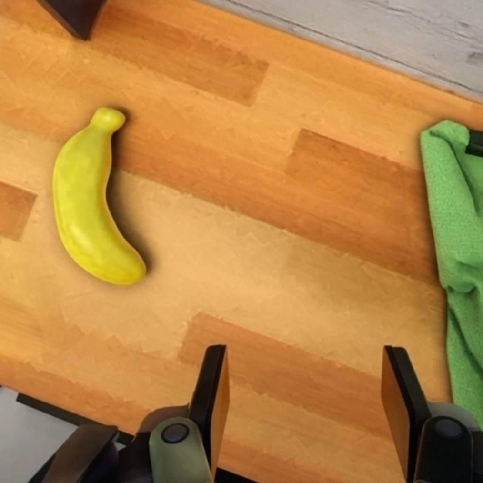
How far are the fingers' ends from the yellow banana at 84,233? Tell me briefly.
Approximately 13.7 cm.
Which way should you move, and how far in each direction, so you point directly at the spot at pixel 137,109? Answer in a sentence.
The offset is 9.5 cm left and 8.2 cm up.
Does the spot at pixel 116,316 lie on the left-hand or right-hand side of the gripper? Answer in a sentence.
It's left for the spot at pixel 116,316.
